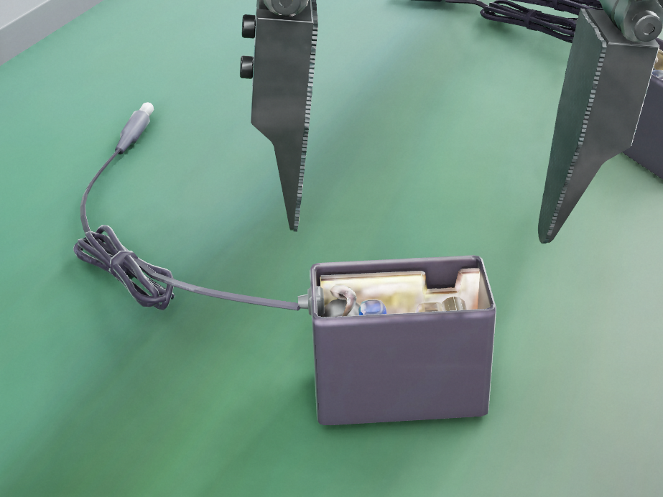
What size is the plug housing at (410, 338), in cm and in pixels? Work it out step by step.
Actual span: about 4.9 cm
Endpoints: (313, 344), (494, 334)
Span in the image = sqrt((494 - 313)^2 + (344 - 334)^2) = 181 px
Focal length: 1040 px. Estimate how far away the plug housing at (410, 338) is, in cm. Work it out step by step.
Distance from the camera = focal length * actual span / span in the image = 1040 * 4.9 / 181 = 28.2 cm
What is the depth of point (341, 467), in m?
0.29
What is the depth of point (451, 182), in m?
0.41
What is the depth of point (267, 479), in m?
0.28
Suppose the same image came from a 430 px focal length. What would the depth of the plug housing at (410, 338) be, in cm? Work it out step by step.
Distance from the camera = focal length * actual span / span in the image = 430 * 4.9 / 181 = 11.6 cm
